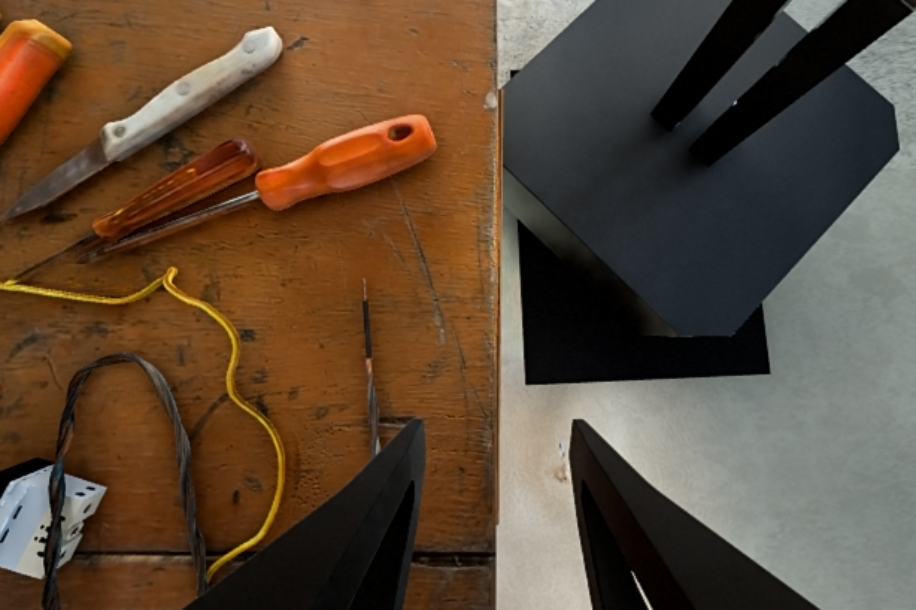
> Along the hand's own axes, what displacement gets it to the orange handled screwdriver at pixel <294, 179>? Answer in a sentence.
Reaching the orange handled screwdriver at pixel <294, 179> means the fingers travel 10.3 centimetres left, 5.1 centimetres up and 12.4 centimetres forward.
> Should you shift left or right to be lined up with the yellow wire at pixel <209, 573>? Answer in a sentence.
Compared with the jaws, the yellow wire at pixel <209, 573> is off to the left.
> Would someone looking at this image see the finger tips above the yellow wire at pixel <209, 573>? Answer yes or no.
Yes.
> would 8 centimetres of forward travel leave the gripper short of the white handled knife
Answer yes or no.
Yes.
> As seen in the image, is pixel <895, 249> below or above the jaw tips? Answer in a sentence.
In the image, pixel <895, 249> is above the jaw tips.
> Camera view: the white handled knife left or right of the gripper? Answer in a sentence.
For alignment with the white handled knife, the direction of travel is left.
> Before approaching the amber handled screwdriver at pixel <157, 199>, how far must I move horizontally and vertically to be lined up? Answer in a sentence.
To line the gripper up with the amber handled screwdriver at pixel <157, 199>, it should move 17.5 centimetres left and 4.1 centimetres up.
